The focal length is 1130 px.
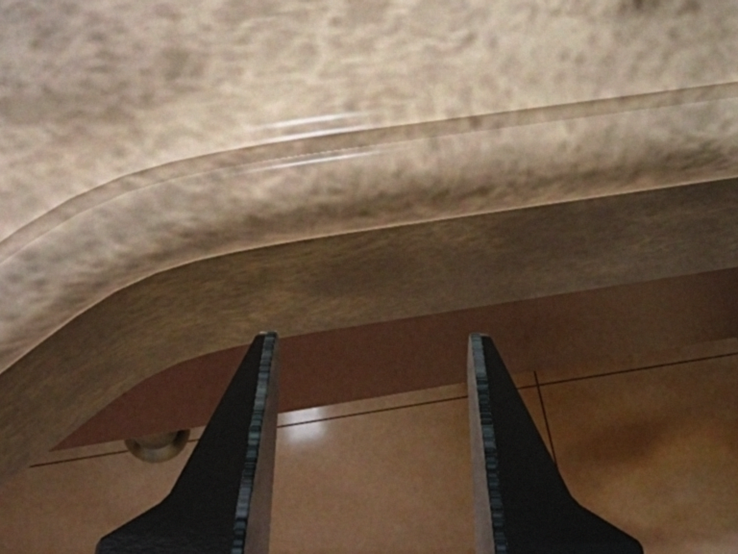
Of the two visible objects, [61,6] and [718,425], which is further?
[718,425]

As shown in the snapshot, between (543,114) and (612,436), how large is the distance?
2.760 feet

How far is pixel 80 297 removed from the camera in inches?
10.42

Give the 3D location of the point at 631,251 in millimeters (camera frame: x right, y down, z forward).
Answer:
(106, -10, 453)

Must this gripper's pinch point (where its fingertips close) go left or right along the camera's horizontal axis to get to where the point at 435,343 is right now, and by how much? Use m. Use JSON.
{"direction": "right", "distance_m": 0.044}

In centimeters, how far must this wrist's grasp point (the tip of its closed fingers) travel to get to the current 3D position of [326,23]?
15.7

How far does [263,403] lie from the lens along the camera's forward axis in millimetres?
118

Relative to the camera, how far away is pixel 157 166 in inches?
10.16

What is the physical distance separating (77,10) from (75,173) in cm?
4.3

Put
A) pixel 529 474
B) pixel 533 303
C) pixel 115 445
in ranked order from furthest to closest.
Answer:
1. pixel 115 445
2. pixel 533 303
3. pixel 529 474

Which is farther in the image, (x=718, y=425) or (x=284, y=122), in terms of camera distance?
(x=718, y=425)

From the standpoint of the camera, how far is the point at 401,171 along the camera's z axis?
0.269 metres

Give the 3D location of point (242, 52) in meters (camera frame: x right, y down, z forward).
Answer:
(-0.030, -0.053, 0.269)

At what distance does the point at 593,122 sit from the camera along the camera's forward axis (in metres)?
0.275

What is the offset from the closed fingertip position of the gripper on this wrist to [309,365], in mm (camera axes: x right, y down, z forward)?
(-39, 50, 609)

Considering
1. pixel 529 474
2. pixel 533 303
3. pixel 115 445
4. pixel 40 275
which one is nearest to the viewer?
pixel 529 474

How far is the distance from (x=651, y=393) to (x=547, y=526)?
102.3cm

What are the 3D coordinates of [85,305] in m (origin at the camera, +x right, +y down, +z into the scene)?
(-0.068, 0.007, 0.270)

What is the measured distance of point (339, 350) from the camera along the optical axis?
28.43 inches

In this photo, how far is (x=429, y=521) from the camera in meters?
1.029

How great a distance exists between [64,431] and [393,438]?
63.0cm

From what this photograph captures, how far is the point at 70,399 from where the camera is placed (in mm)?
422

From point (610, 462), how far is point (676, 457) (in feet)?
0.211

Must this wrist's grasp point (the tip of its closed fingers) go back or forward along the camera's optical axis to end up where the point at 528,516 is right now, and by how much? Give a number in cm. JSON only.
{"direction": "back", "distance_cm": 3.0}

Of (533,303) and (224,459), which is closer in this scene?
(224,459)

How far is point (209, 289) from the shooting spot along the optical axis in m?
0.399

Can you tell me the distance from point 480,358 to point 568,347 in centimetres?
72.1
